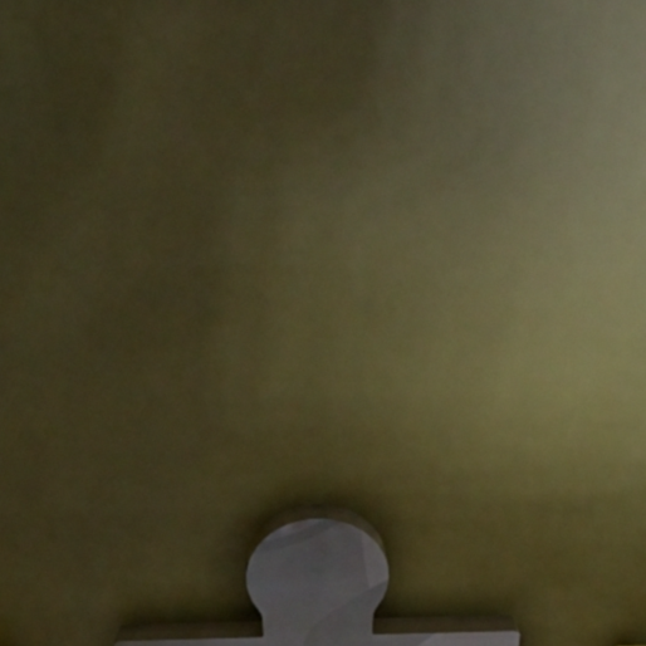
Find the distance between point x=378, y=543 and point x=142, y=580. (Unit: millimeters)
approximately 25 mm
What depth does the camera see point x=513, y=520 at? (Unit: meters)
approximately 0.085 m
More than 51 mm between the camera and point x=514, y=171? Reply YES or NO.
YES
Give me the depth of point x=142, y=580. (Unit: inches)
approximately 3.4 in
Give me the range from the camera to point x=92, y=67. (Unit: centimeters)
approximately 6.8 cm
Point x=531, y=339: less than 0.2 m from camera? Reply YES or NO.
YES
